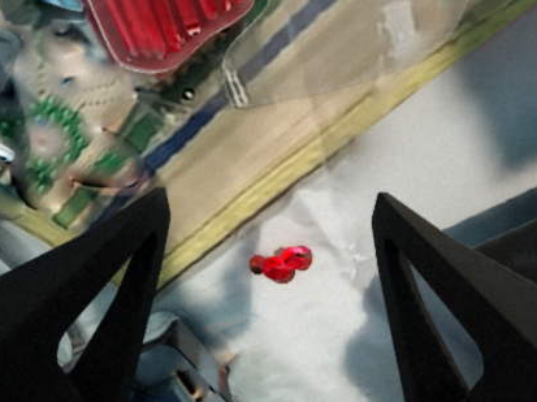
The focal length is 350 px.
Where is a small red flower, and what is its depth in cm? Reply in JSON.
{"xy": [277, 271], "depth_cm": 25.6}
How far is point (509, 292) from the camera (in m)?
0.063
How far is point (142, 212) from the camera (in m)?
0.097
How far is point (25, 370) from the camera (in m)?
0.055
